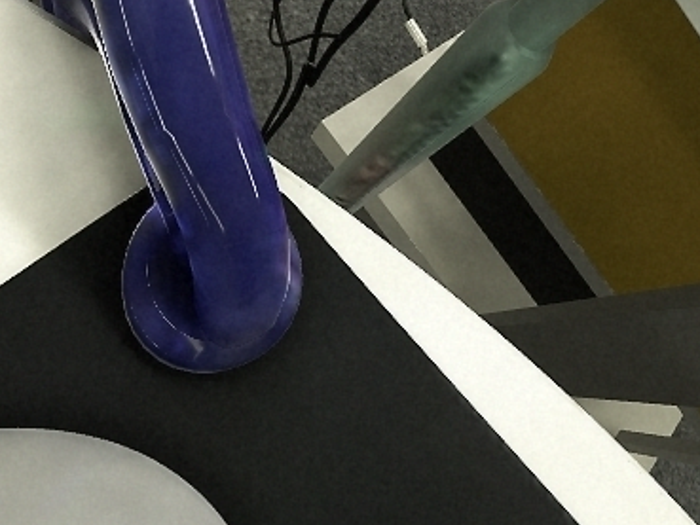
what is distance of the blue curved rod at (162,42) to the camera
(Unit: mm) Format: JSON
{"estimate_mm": 60}
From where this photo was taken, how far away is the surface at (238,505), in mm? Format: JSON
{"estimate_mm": 86}
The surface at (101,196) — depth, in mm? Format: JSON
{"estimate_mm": 90}
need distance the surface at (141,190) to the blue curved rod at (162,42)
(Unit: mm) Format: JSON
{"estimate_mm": 36}
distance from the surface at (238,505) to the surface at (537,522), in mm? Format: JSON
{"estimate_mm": 63}
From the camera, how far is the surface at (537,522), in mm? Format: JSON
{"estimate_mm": 105}
